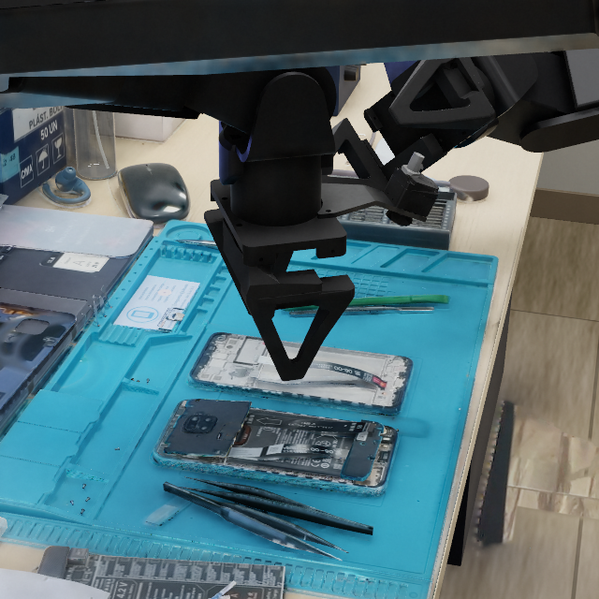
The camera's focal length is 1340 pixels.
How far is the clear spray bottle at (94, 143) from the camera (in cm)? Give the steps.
True span ~ 3.8 cm
Opposite edges: (75, 144), (114, 142)
Span in pixels = sqrt((114 - 75)**2 + (144 - 142)**2) = 39 px
Depth = focal length * true span / span in pixels = 1340 * 3.8 / 39 = 130.6 cm
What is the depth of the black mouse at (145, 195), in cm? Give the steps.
True span ~ 6.0 cm
Opposite edges: (123, 200), (186, 186)
Span in pixels = sqrt((186 - 123)**2 + (200 - 186)**2) = 65 px
Depth = focal length * true span / span in pixels = 1340 * 6.0 / 65 = 123.7 cm
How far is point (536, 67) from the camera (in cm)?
107.9
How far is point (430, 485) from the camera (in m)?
0.900
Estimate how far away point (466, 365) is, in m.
1.035
